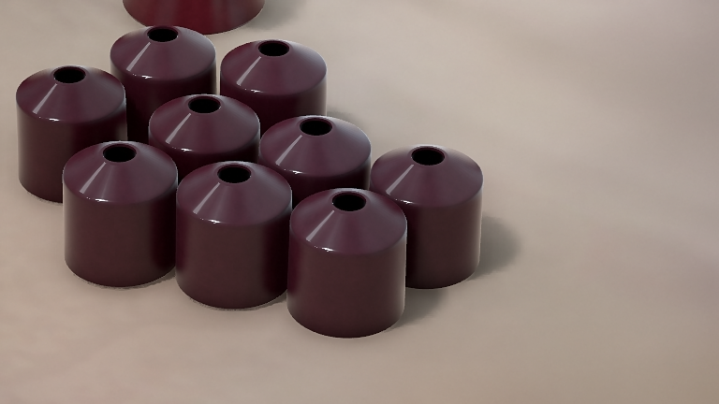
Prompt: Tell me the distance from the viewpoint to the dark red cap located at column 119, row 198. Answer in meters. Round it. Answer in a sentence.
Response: From the lens, the dark red cap located at column 119, row 198 is about 0.61 m away.

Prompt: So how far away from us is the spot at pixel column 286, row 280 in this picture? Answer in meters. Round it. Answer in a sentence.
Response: Looking through the camera, the spot at pixel column 286, row 280 is about 0.62 m away.

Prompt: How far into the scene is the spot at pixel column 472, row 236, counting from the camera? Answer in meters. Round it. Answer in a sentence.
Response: The spot at pixel column 472, row 236 is at a depth of 0.62 m.

